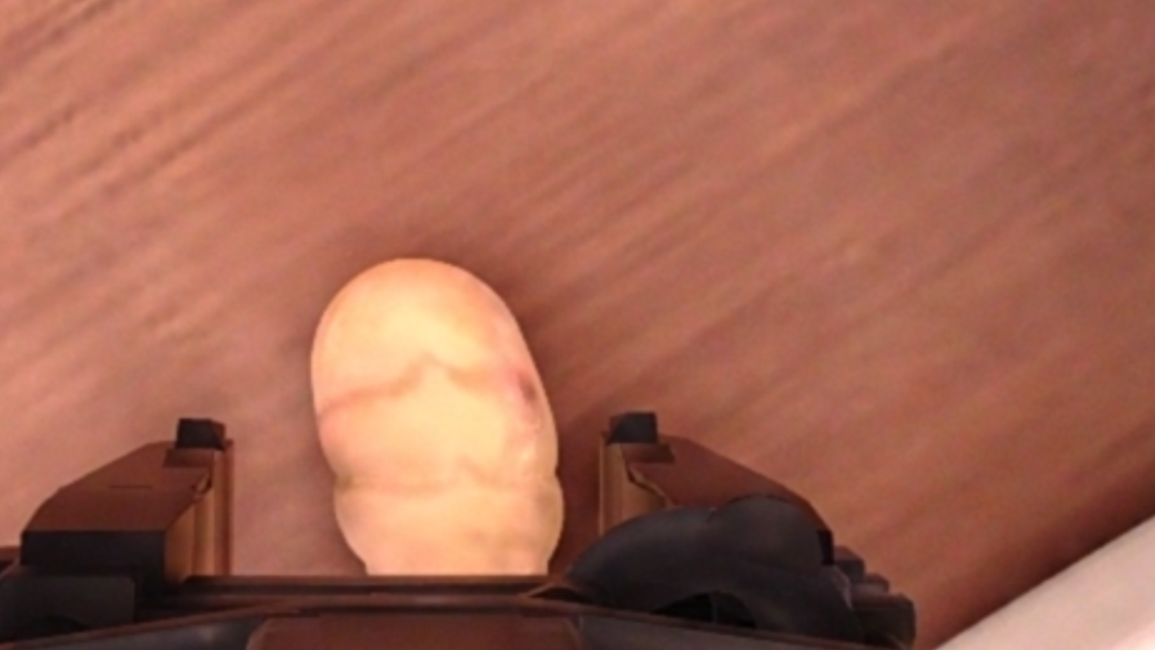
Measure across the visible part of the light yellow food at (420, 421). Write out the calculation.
Real span ≈ 3.1 cm
Edge pixels: (318, 431), (549, 410)
Span in the image = sqrt((549 - 318)^2 + (431 - 410)^2) = 232 px
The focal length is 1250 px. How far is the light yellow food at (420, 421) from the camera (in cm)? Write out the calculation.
Depth = focal length * real span / span in the image = 1250 * 3.1 / 232 = 16.7 cm
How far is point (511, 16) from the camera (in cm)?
17.2
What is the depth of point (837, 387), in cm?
18.1
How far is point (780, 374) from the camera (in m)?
0.181
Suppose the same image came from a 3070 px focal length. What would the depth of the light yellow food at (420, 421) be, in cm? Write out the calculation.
Depth = focal length * real span / span in the image = 3070 * 3.1 / 232 = 41.0 cm
